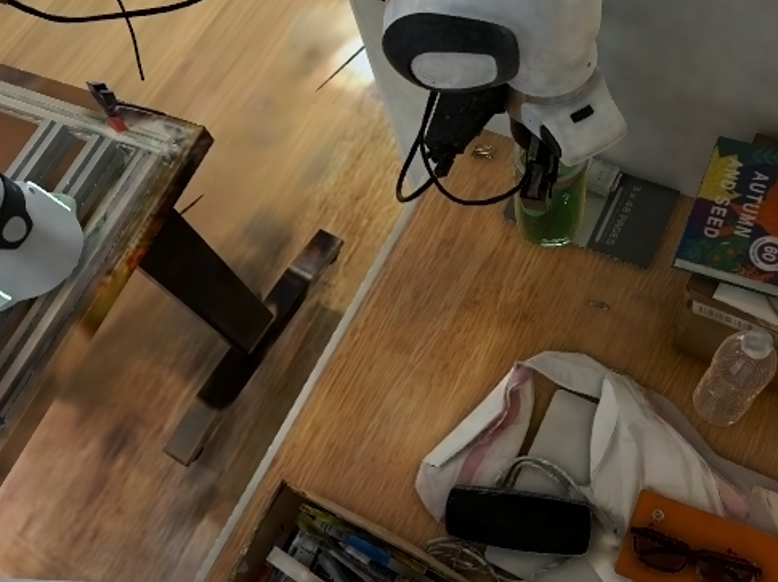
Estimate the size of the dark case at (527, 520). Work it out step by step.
Physical size ≈ 16.6 cm
Endpoints: (444, 509), (591, 530)
Size in pixels = √((591 - 444)² + (530 - 509)²) = 148 px
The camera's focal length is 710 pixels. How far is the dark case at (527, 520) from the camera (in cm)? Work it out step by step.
Depth = focal length × physical size / size in pixels = 710 × 16.6 / 148 = 79.6 cm
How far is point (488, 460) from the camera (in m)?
0.853
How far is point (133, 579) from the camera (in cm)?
156.8
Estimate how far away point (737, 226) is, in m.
0.728
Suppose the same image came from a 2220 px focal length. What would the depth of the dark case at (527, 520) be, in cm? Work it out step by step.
Depth = focal length × physical size / size in pixels = 2220 × 16.6 / 148 = 249.0 cm
